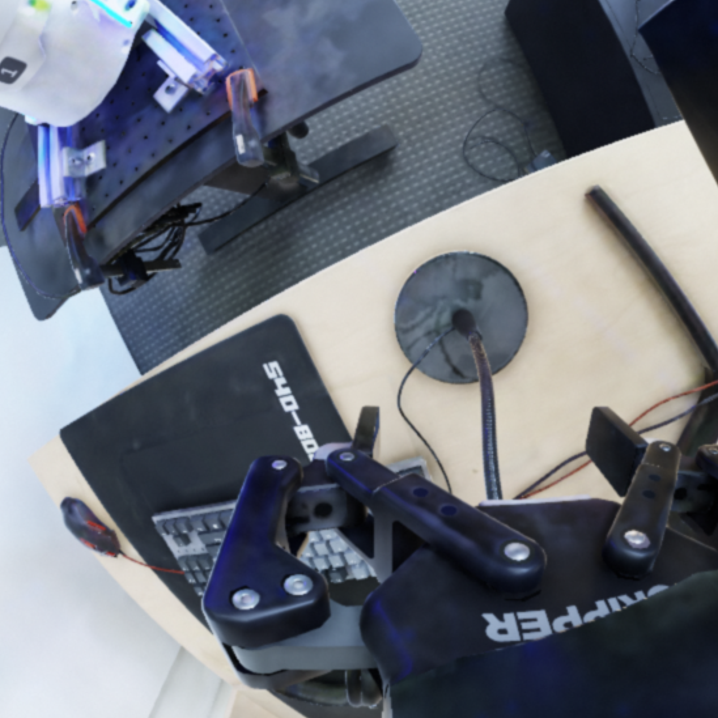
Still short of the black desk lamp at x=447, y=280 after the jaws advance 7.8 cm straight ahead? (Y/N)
Y
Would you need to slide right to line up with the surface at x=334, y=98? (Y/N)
N
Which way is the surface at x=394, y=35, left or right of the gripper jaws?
left
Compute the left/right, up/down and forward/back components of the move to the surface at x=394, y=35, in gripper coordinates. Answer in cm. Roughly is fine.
left 4 cm, up 29 cm, forward 24 cm
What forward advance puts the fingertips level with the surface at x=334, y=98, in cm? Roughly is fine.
24 cm
